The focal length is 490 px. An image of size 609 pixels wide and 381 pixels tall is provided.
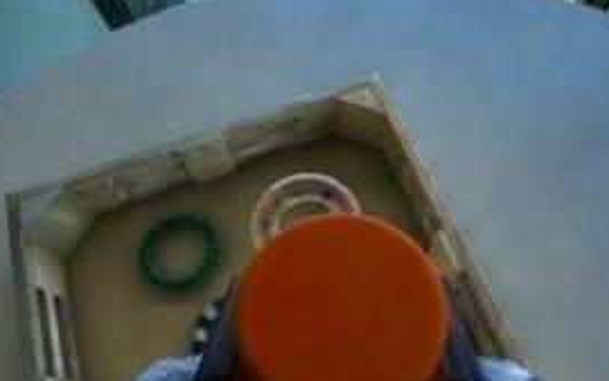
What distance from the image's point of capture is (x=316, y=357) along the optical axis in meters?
0.083

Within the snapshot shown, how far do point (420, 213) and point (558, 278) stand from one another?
0.112 m

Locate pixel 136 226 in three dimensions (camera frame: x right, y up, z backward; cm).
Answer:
(-13.0, -2.9, -39.6)

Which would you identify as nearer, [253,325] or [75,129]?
[253,325]

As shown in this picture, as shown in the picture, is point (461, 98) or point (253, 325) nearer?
point (253, 325)

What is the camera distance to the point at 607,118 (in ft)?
1.307

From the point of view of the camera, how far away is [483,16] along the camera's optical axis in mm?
462

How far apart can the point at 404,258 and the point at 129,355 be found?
313mm

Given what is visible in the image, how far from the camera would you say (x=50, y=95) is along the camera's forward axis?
472mm

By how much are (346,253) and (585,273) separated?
32.4 centimetres

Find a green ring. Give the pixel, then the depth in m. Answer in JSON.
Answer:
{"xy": [145, 264], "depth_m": 0.372}

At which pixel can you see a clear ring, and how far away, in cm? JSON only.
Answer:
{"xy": [269, 224], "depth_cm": 36.2}

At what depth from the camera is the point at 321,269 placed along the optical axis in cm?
9.1

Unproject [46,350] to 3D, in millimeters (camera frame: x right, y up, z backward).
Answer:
(-165, -104, -329)

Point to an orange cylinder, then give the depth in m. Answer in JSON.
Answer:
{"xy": [368, 291], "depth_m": 0.088}

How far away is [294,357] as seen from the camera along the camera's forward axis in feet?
0.273

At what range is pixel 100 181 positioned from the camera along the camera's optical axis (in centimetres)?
36.9

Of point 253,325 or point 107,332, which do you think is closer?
point 253,325

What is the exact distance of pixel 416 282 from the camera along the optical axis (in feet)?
0.289

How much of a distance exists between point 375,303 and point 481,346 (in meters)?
0.270
